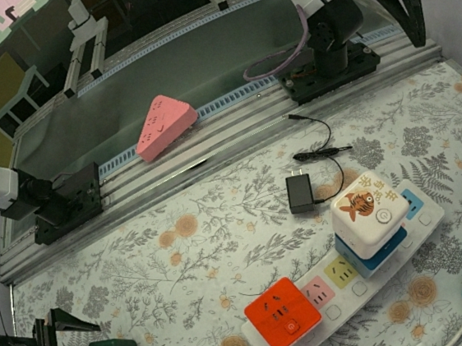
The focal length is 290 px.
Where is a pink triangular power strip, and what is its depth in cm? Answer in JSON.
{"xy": [168, 114], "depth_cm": 51.1}
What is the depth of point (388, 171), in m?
0.414
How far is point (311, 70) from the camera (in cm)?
51.4
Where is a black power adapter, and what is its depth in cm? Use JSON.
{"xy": [300, 191], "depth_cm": 39.8}
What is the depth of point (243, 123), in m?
0.515
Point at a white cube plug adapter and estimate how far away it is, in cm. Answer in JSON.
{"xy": [371, 214], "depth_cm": 23.8}
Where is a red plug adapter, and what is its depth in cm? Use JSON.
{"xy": [281, 318], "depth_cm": 26.2}
